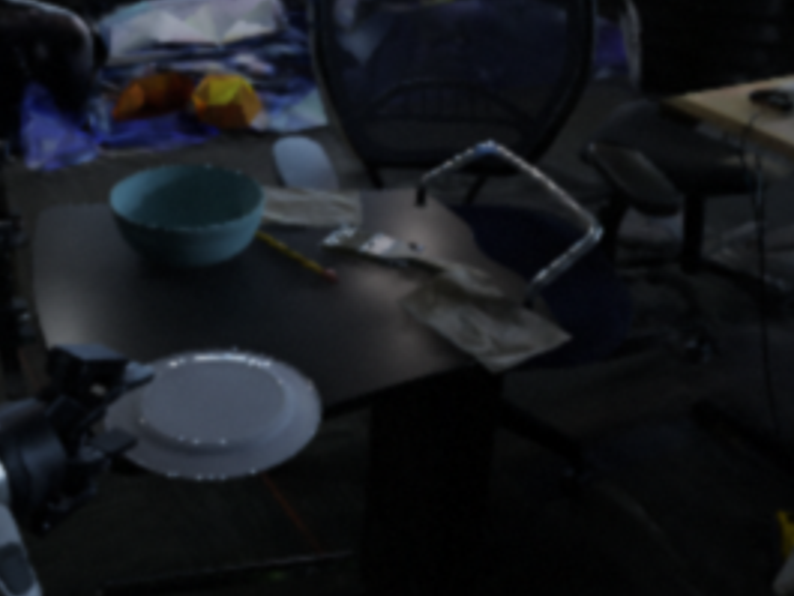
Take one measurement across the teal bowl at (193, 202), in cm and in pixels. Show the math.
Physical size ~ 15.5 cm
Edges: (113, 215), (260, 215)
Apparent size = 260 - 113 = 147 px
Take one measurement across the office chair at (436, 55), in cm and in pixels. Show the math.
Physical size ~ 52.5 cm
Edges: (311, 55), (596, 55)
Apparent size = 596 - 311 = 285 px
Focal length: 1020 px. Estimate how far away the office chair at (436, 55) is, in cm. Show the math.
Distance = focal length * physical size / apparent size = 1020 * 52.5 / 285 = 187.9 cm
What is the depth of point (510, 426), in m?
1.90
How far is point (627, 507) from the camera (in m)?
1.90
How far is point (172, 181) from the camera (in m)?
1.22
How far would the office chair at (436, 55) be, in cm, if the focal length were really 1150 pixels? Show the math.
Distance = focal length * physical size / apparent size = 1150 * 52.5 / 285 = 211.8 cm
